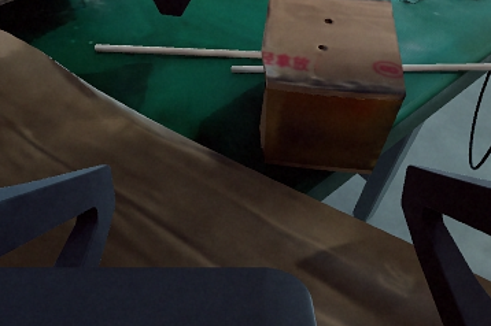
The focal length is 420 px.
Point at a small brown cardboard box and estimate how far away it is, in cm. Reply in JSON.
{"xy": [342, 73], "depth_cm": 20.4}
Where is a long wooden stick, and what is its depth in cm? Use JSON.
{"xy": [187, 51], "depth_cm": 31.4}
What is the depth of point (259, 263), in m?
0.175
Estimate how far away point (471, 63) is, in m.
0.320
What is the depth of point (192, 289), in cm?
4.5
